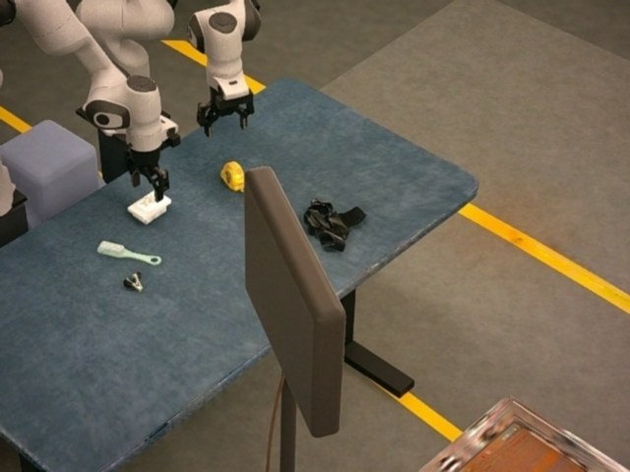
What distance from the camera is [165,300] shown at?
3455 mm

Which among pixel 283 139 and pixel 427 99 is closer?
pixel 283 139

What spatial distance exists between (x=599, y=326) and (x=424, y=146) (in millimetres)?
1036

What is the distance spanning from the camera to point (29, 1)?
3.23m

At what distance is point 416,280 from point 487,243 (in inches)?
12.21

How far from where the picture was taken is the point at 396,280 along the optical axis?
182.78 inches

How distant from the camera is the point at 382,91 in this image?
17.794 feet

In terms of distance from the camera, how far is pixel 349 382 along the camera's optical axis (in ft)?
14.12

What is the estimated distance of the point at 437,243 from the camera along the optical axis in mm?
4784

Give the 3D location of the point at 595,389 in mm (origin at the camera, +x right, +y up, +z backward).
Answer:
(838, -461, -4305)

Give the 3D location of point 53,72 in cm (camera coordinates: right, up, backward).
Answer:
(-99.3, 62.3, -546.8)

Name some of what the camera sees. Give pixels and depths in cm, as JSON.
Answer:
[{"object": "white rectangular plate", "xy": [150, 206], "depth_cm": 366.4}, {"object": "yellow tape measure", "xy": [231, 173], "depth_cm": 373.6}, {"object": "black strap", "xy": [324, 224], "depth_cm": 362.4}]

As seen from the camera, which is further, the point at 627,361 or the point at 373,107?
the point at 373,107

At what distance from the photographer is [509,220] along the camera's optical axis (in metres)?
4.88

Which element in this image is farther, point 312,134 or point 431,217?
point 312,134

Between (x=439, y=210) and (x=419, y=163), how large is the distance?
0.20 m

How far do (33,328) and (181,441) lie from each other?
2.873 ft

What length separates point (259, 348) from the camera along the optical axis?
10.965ft
